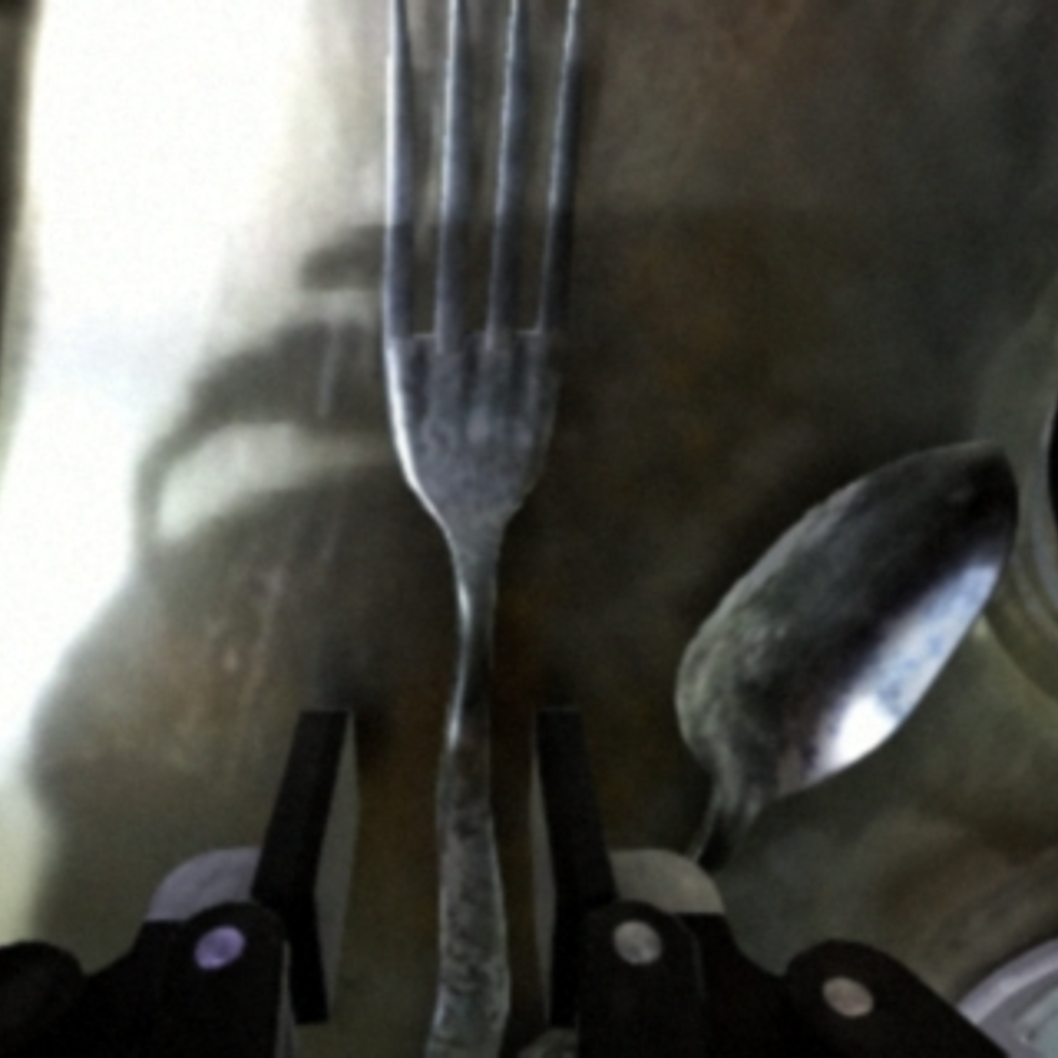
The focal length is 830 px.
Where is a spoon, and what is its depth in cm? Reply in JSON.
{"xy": [844, 586], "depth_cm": 12.2}
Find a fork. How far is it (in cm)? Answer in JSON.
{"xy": [471, 438], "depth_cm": 11.1}
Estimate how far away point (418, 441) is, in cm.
11.1
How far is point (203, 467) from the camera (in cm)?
11.6
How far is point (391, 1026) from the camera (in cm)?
15.8
